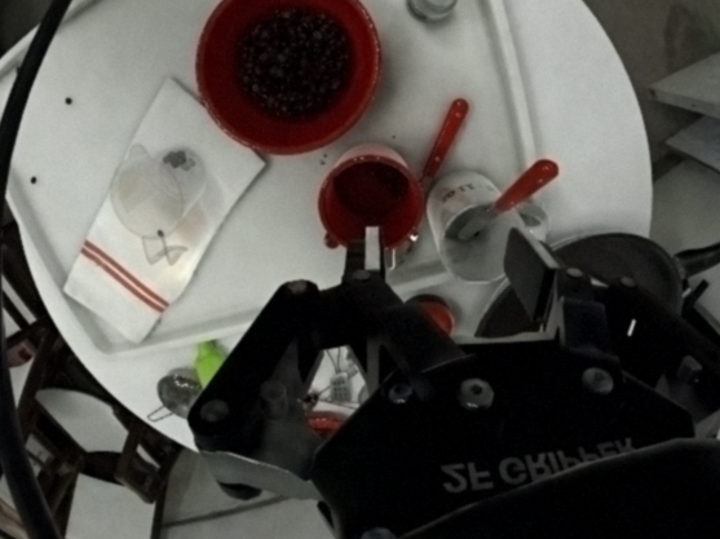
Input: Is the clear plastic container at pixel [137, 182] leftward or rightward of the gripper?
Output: left
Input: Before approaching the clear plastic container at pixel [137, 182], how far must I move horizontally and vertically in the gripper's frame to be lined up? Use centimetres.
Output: 27.3 centimetres left and 2.6 centimetres down
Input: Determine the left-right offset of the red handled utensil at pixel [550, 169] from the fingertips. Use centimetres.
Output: 8.1 centimetres right
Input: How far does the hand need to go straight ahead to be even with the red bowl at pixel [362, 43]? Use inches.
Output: 8.7 inches
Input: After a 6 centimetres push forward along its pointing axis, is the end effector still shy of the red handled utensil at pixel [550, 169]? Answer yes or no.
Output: yes
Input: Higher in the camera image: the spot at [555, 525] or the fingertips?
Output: the fingertips
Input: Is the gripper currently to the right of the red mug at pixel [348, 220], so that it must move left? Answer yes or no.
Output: yes
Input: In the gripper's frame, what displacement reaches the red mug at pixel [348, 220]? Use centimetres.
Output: 5.2 centimetres left, 7.8 centimetres down and 22.5 centimetres forward
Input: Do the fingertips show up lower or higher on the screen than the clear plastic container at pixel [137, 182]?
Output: lower
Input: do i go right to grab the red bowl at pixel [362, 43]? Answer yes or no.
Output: no
